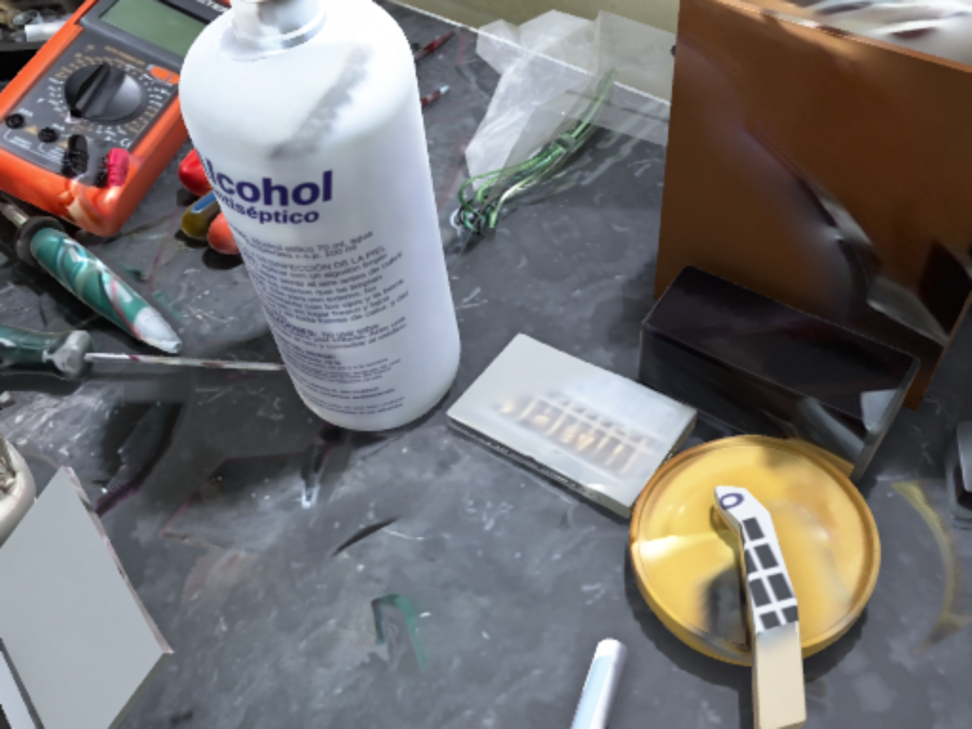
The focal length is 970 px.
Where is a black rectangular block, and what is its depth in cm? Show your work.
Pixel: (733, 329)
Endpoints: (649, 312), (891, 422)
Size in pixels = √((891 - 649)² + (422 - 312)²) = 266 px
True size ≈ 11.2 cm
Distance from the camera = focal length · true size / size in pixels = 970 · 11.2 / 266 = 40.8 cm
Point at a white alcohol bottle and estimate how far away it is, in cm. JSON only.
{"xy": [304, 109], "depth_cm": 32.4}
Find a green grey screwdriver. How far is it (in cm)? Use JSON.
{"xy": [44, 352], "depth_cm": 48.8}
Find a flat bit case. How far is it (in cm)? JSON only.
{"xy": [597, 426], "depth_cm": 44.7}
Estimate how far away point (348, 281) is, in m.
0.38
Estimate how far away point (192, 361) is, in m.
0.49
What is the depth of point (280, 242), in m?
0.36
